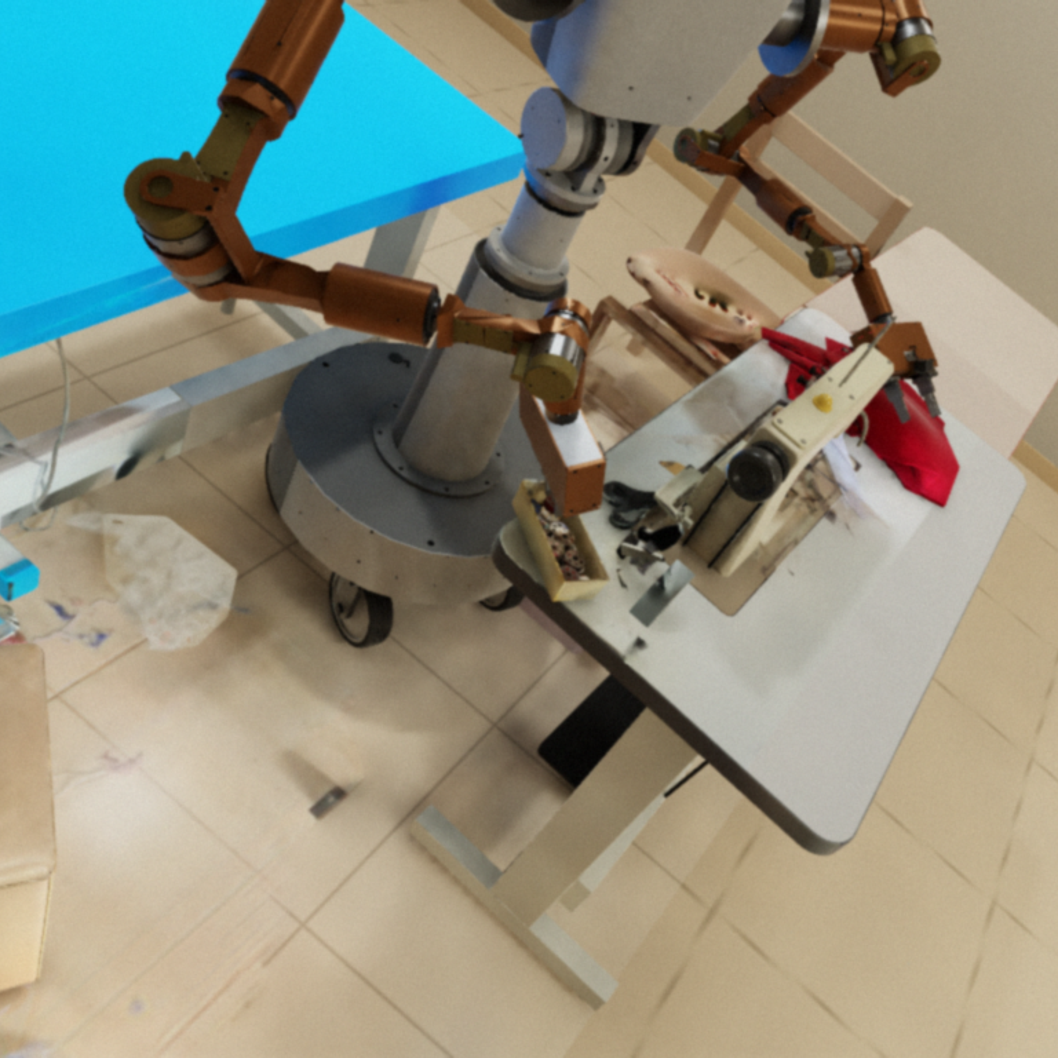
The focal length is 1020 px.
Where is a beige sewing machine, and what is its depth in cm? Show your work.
Location: (781, 518)
Endpoints: (735, 439), (820, 516)
Size in pixels = √((820 - 735)² + (516 - 439)²) = 115 px
Physical size ≈ 17.6 cm
Depth = focal length × physical size / size in pixels = 1020 × 17.6 / 115 = 156.1 cm
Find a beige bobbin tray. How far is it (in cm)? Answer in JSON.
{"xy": [553, 586], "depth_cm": 116.8}
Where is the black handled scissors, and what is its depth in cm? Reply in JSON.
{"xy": [624, 506], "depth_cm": 133.1}
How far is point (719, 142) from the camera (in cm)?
180.4
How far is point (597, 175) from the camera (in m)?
1.49
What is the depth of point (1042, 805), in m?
2.57
